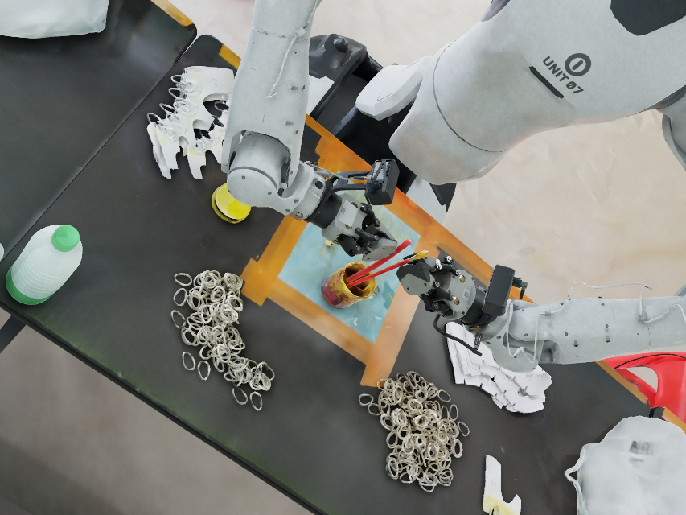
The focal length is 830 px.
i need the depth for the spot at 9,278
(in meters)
1.13 m

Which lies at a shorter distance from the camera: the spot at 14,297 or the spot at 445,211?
The spot at 14,297

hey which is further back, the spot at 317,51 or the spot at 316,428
The spot at 317,51

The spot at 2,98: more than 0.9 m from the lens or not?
Yes

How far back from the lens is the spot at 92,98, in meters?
1.31 m

